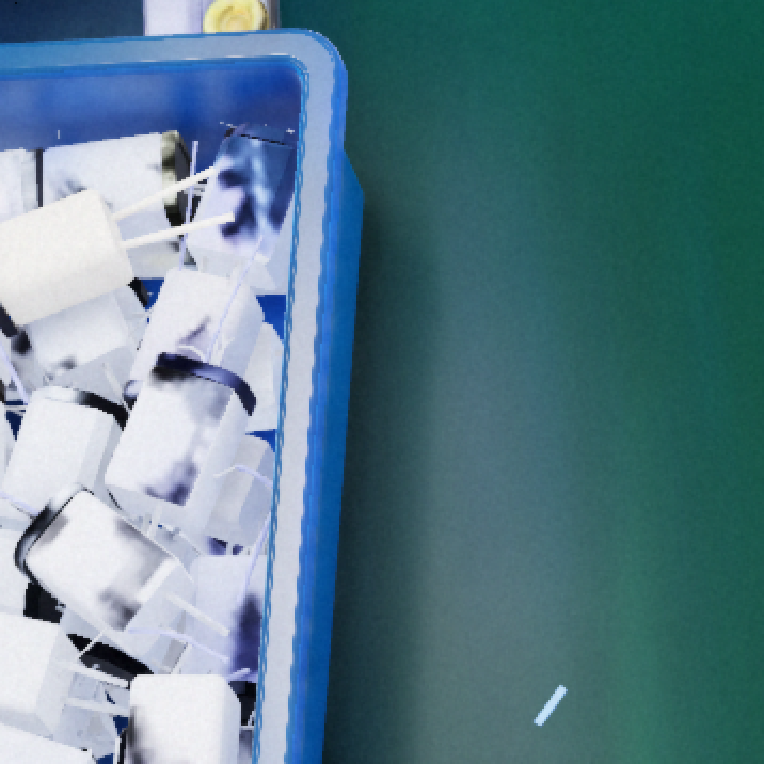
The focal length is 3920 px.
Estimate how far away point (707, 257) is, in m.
1.170
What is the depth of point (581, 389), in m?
1.159
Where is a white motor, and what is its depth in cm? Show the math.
Location: (73, 235)
Endpoints: (0, 224), (38, 317)
Apparent size = √((38 − 0)² + (317 − 224)²) = 100 px
Real size ≈ 3.0 cm
Distance = focal length × real size ÷ apparent size = 3920 × 3.0 ÷ 100 = 117.6 cm
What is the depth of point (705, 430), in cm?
114.3
